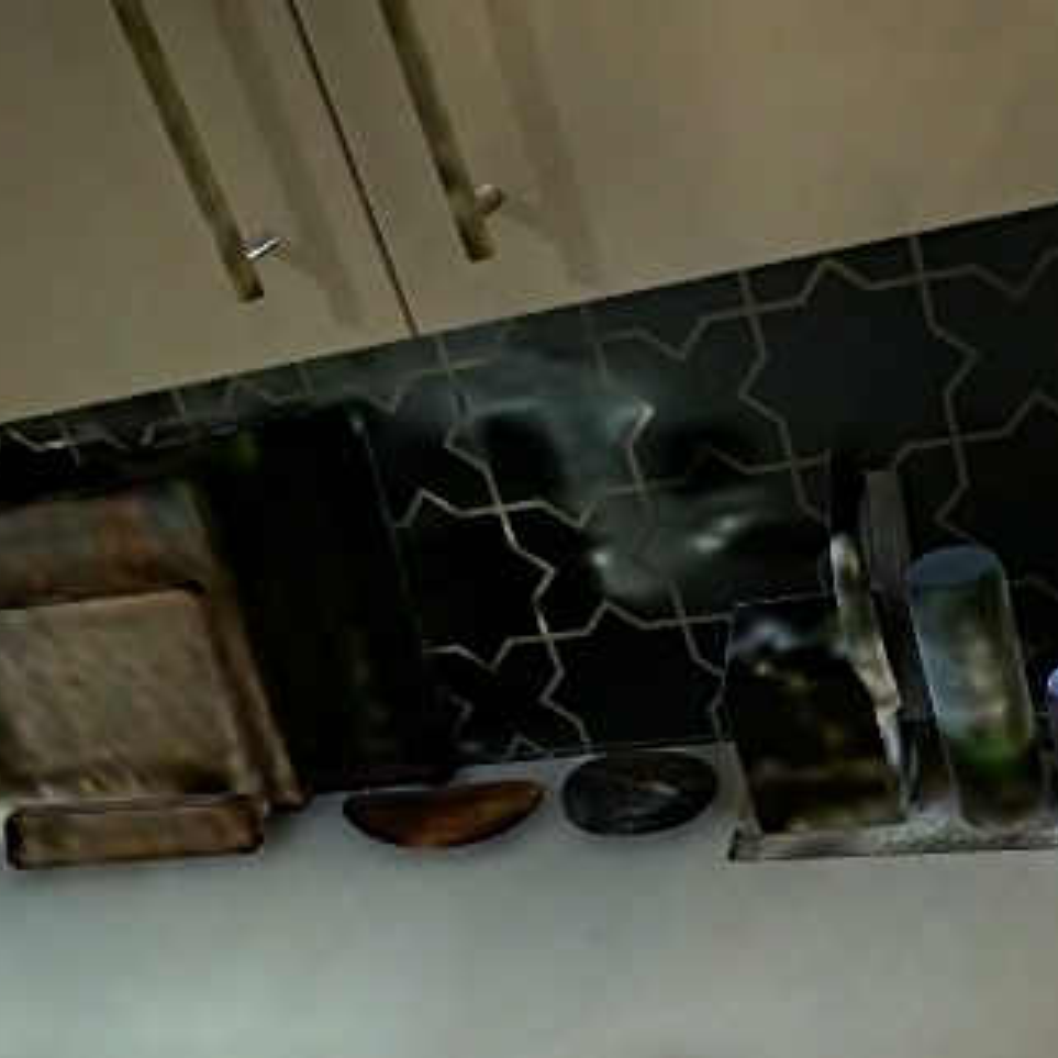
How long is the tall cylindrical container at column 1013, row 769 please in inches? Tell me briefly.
Roughly 7.2 in at its longest.

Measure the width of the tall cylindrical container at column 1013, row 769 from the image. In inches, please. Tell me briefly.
I'd put it at 2.2 in.

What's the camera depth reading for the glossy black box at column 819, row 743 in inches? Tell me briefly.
Maybe 36.5 in.

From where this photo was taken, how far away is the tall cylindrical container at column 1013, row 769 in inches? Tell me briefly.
Somewhere near 34.9 in.

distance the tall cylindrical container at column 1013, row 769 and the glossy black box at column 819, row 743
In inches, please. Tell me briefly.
It comes to 4.8 in.

